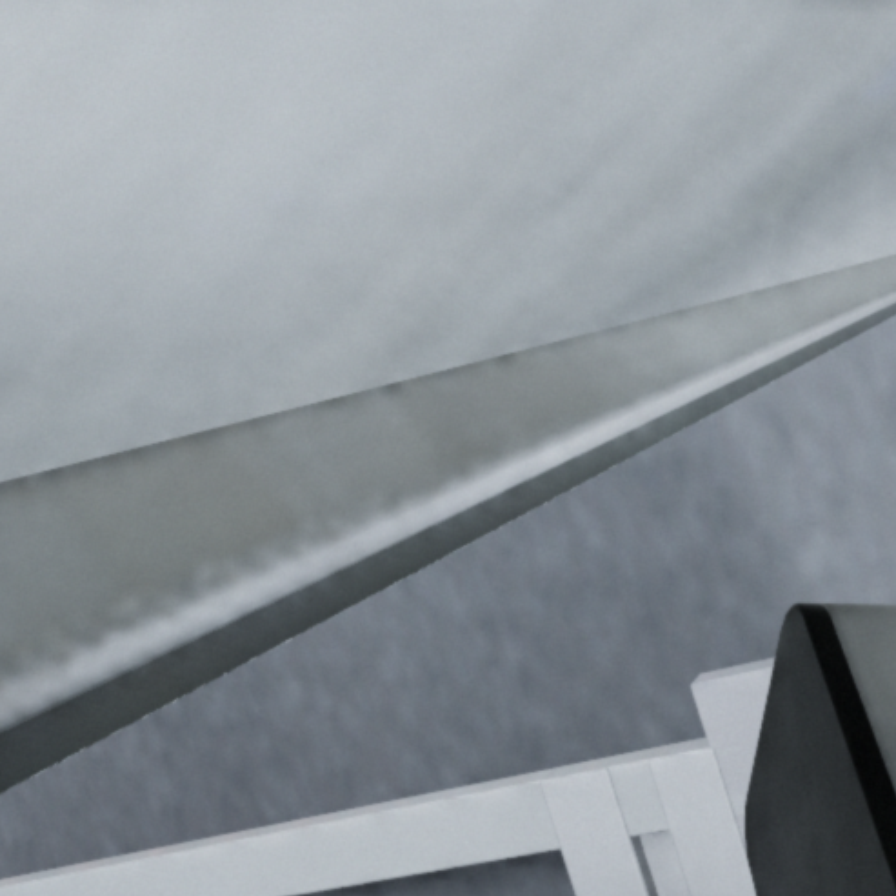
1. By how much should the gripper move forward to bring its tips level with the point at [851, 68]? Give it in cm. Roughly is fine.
7
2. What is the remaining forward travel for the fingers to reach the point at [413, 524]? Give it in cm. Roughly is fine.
13
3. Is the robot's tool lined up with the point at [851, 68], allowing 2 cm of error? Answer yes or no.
No
